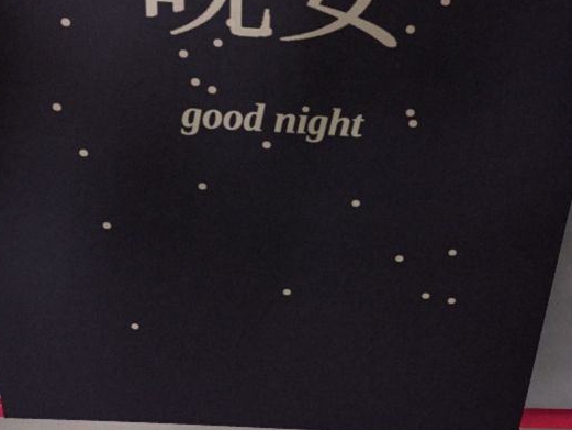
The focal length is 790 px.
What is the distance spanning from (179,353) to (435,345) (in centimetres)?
4.4

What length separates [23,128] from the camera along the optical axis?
116mm

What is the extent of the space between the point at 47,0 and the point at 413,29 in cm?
5.0

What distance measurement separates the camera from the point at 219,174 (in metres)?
0.12

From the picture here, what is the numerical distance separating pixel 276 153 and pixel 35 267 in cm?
4.3

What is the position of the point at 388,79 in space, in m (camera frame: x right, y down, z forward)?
(0.015, -0.019, 0.113)

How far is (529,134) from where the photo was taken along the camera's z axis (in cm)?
11.7

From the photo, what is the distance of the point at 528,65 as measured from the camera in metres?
0.11

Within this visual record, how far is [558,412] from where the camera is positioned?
0.567 ft

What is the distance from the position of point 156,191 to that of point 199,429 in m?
0.09

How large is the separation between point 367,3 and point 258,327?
0.06 metres

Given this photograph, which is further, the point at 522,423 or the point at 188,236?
the point at 522,423

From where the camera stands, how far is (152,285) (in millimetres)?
129

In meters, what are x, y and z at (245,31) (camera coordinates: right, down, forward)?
(-0.006, -0.025, 0.110)

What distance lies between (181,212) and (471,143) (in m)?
0.04

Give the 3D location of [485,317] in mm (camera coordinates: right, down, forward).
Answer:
(33, 17, 132)

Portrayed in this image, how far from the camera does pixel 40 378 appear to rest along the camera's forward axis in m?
0.14

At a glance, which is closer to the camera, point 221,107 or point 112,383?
point 221,107

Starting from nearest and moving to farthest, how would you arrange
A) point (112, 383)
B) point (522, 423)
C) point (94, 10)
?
point (94, 10) < point (112, 383) < point (522, 423)

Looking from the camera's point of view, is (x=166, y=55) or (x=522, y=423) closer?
(x=166, y=55)

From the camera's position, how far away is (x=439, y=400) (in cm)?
14.0

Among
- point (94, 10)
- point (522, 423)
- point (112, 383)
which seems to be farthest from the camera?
point (522, 423)

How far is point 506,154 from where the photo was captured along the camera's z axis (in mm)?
118
